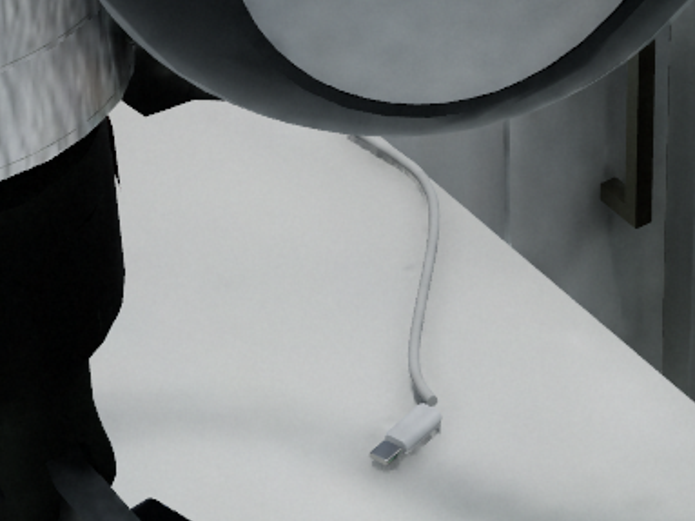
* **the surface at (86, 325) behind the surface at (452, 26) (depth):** 16 cm
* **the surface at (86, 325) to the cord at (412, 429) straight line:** 29 cm
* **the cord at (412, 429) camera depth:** 97 cm
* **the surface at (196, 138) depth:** 109 cm
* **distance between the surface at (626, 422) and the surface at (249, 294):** 12 cm
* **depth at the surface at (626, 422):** 98 cm
